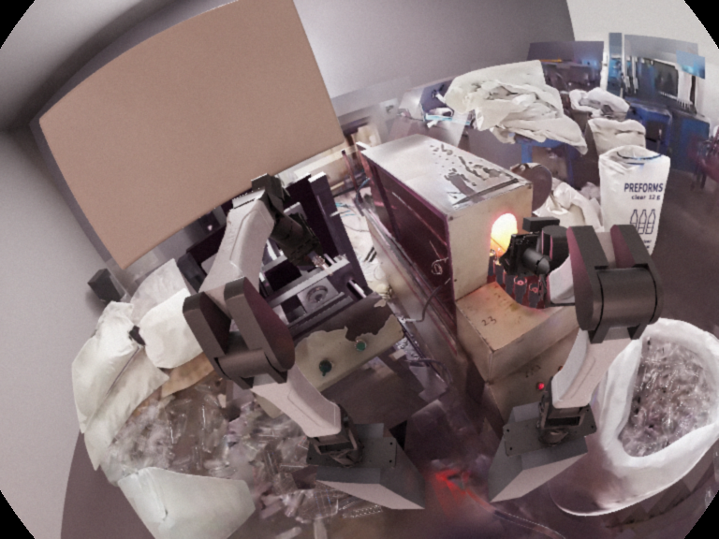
the large tan box at (137, 123) distance to camera: 0.438 metres.
the steel mould block at (324, 289) distance from lens: 0.856 metres.
estimated depth of pixel (150, 212): 0.537 metres.
pixel (600, 264) depth (from camera): 0.222 metres.
nearest pick (pixel (156, 127), pixel (398, 267)): Pixel (156, 127).
camera range to pixel (218, 161): 0.570 metres.
camera range to pixel (271, 139): 0.606 metres.
